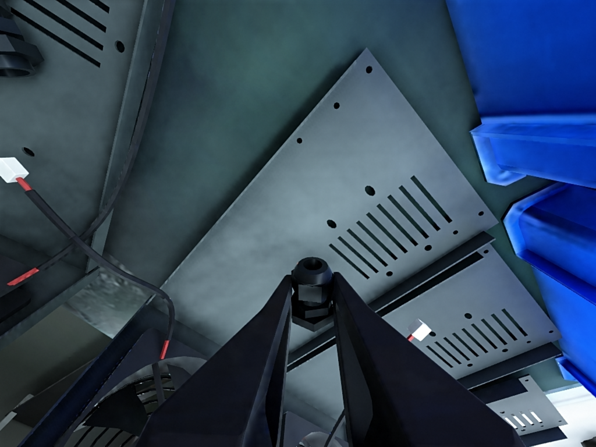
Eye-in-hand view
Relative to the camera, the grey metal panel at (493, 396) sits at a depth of 16.8cm.
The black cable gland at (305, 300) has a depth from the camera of 9.9cm.
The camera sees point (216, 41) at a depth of 9.2cm.
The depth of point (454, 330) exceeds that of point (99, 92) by 5.6cm.
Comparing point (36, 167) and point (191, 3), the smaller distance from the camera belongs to point (191, 3).
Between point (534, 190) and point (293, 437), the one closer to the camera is point (534, 190).
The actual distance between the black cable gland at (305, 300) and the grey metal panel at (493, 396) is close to 19.2cm.
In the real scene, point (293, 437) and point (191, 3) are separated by 25.1cm, point to point.
